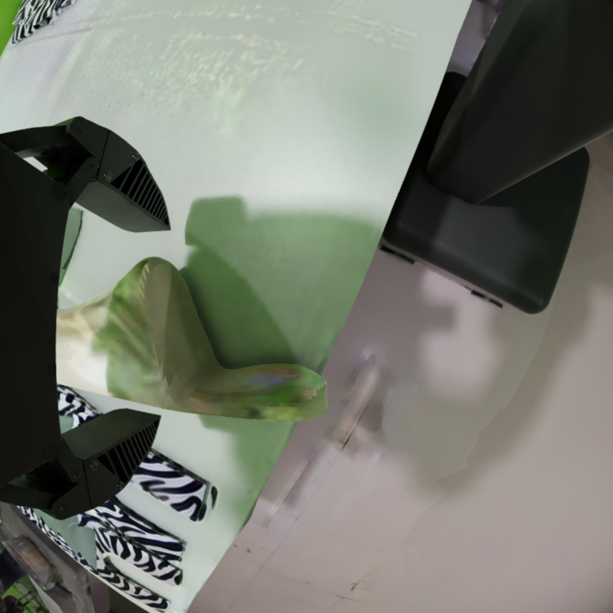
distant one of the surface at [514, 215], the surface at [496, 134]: surface at [514, 215]
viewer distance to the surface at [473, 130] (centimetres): 32.8
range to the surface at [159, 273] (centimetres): 16.3
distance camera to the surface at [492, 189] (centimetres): 46.9
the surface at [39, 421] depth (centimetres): 6.0
